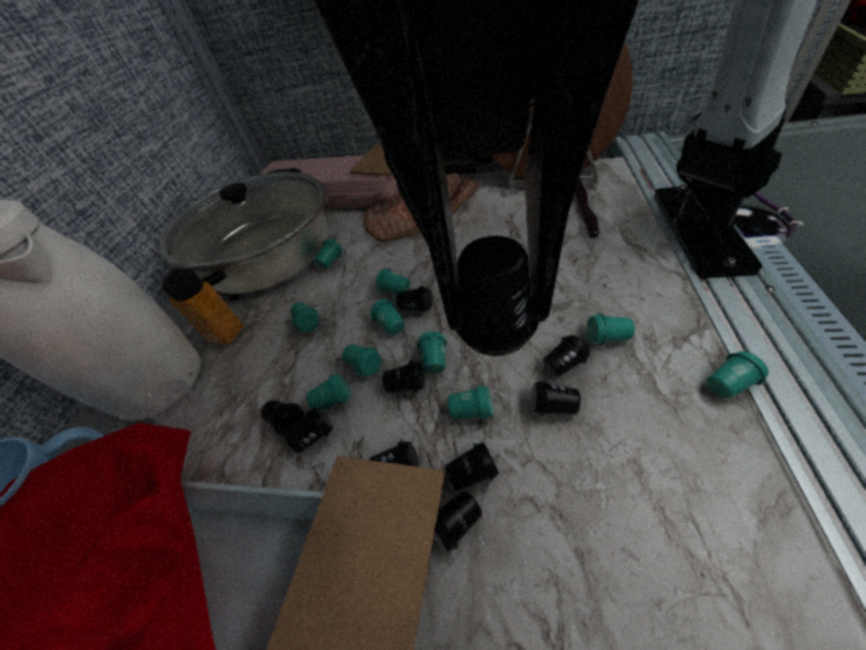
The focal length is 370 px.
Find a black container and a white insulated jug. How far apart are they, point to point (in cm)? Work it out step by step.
Black container: at (506, 316), depth ≈ 13.9 cm
White insulated jug: at (89, 301), depth ≈ 36.4 cm
Difference in the image plane ≈ 36.3 cm
Depth difference = 36.4 - 13.9 = 22.5 cm
Distance = √(difference in the image plane² + depth difference²) = √(36.3² + 22.5²) = 42.7 cm
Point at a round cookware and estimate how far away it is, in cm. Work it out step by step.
Position in the image: (274, 203)
Edge pixels: (161, 252), (321, 187)
Size in the image = √((321 - 161)² + (252 - 187)²) = 173 px
Real size ≈ 26.2 cm
Distance from the camera = focal length × real size / size in the image = 370 × 26.2 / 173 = 56.0 cm
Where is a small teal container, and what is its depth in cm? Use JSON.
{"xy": [725, 379], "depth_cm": 35.0}
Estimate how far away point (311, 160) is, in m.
0.763
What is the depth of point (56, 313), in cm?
34.5
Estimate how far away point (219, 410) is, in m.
0.453
